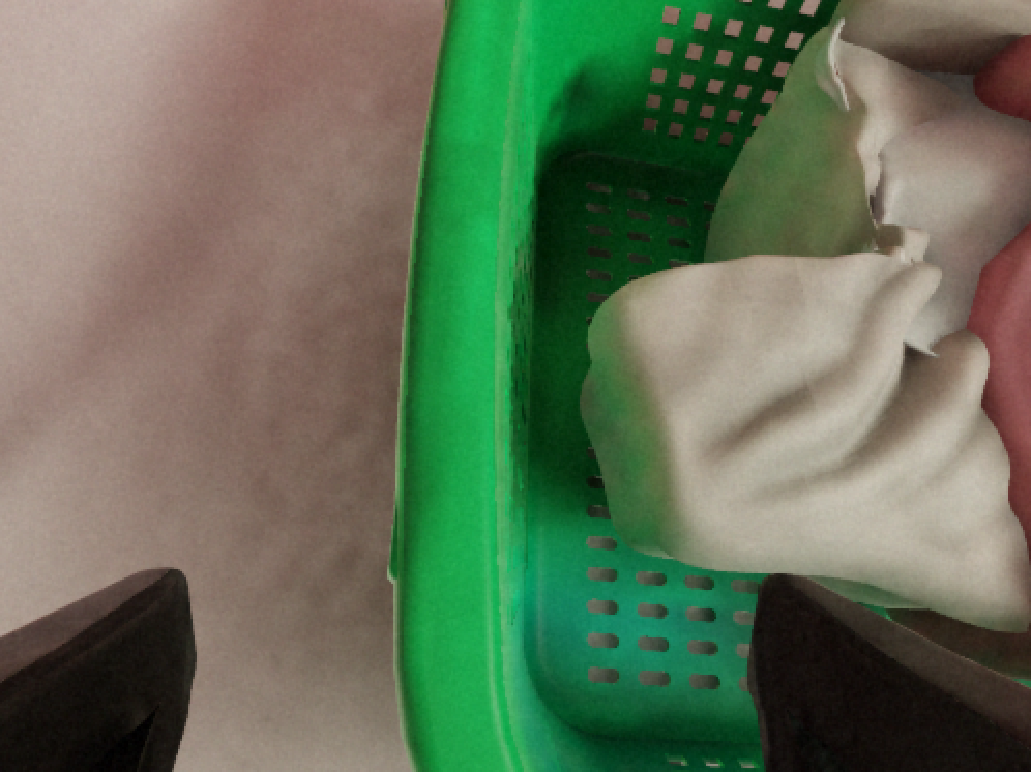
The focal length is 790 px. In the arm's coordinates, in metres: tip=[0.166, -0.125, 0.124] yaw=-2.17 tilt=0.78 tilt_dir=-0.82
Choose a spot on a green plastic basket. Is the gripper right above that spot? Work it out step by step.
Green plastic basket: at (487, 392)
Where the gripper would land: (419, 648)
Error right in the image: about 0.011 m
Error up in the image: about 0.041 m
Image right, in the arm's axes = (cos(yaw), sin(yaw)) = (cos(-2.17), sin(-2.17)) = (-0.564, -0.826)
Image up, in the arm's axes = (-sin(yaw), cos(yaw)) = (0.826, -0.564)
Move = error right * image right + error up * image up = 0.011 * (-0.564, -0.826) + 0.041 * (0.826, -0.564) = (0.028, -0.032) m
Target = tip + move = (0.166, -0.125) + (0.028, -0.032) = (0.194, -0.157) m
Length of the move = sqrt(0.028^2 + (-0.032)^2) = 0.043 m
Lined up (within 0.02 m)? 0.043 >= 0.02, so no
